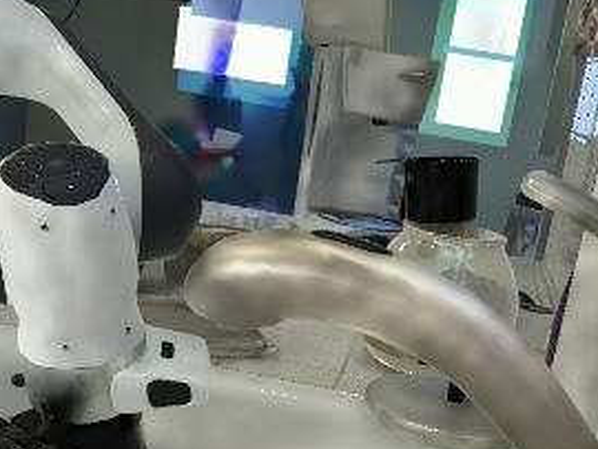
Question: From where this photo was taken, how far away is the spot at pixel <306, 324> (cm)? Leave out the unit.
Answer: 107.8

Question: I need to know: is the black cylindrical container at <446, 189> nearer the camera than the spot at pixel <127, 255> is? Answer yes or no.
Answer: no

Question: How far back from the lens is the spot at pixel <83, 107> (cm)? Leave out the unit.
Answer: 79.5

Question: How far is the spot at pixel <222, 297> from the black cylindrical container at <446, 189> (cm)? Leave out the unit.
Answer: 51.6

